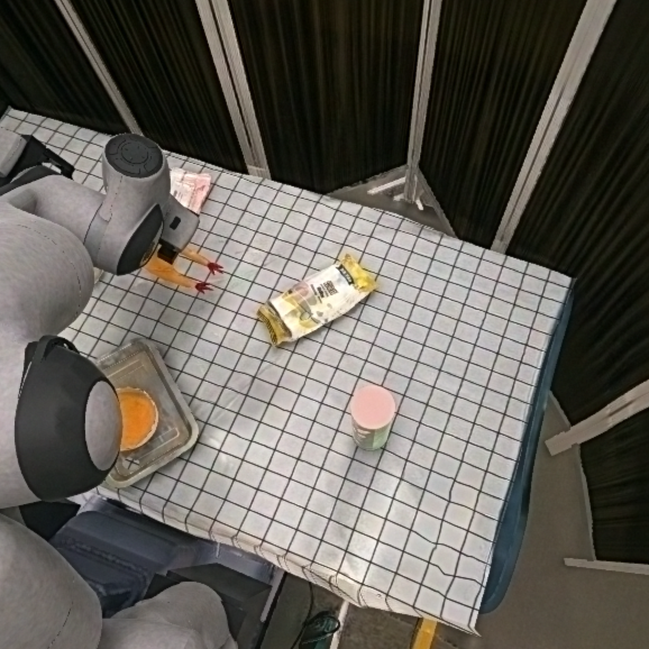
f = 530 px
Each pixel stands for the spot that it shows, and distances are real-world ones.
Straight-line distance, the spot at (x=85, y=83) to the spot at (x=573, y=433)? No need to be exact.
172 cm
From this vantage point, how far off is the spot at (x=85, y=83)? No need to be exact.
161 cm
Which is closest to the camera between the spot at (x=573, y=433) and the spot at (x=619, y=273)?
The spot at (x=619, y=273)
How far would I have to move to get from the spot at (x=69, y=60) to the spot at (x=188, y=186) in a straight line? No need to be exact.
68 cm
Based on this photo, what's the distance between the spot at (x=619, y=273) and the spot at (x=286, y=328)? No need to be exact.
64 cm
